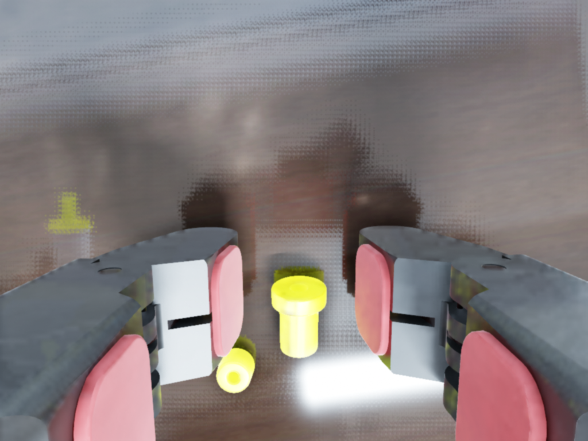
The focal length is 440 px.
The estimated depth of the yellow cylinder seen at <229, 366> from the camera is 186 mm.
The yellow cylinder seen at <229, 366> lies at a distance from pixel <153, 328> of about 75 mm.
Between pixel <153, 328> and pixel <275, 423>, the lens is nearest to pixel <153, 328>.
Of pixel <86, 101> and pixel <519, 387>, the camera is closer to pixel <519, 387>.
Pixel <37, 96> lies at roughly 179 mm from the camera.
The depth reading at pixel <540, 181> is 183 mm.
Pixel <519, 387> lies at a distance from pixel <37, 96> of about 193 mm.
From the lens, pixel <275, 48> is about 175 mm away.
